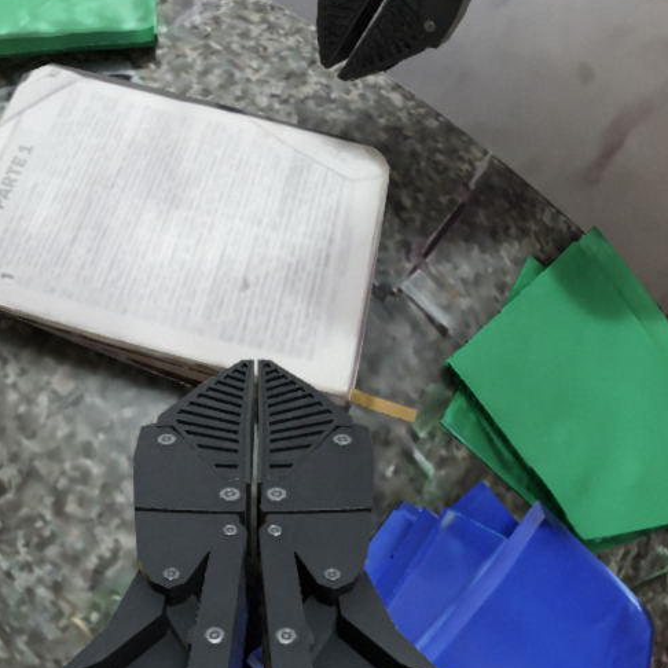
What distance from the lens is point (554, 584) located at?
0.21 meters

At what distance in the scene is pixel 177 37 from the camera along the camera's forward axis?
316mm

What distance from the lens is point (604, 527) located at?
27.2 centimetres

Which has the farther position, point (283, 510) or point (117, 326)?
point (117, 326)

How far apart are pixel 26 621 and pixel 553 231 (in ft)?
1.24

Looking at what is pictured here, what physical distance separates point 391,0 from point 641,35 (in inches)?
16.75

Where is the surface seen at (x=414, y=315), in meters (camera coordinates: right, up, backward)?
(0.044, 0.010, -0.298)

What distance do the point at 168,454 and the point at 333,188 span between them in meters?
0.17

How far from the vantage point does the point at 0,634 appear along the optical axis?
0.20 meters

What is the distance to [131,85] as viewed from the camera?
253mm

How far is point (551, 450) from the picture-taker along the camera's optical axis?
27.6 cm

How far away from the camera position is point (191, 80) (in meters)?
0.31

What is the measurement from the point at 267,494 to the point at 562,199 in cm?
70.8

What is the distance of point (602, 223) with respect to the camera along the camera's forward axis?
687 millimetres

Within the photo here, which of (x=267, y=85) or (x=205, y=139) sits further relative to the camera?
(x=267, y=85)

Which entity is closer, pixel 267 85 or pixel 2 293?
pixel 2 293

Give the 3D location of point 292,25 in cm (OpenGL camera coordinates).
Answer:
(-2.5, 21.7, -34.2)

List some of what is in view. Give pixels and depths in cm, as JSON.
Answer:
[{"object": "thick white book", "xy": [234, 202], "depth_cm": 25.2}]
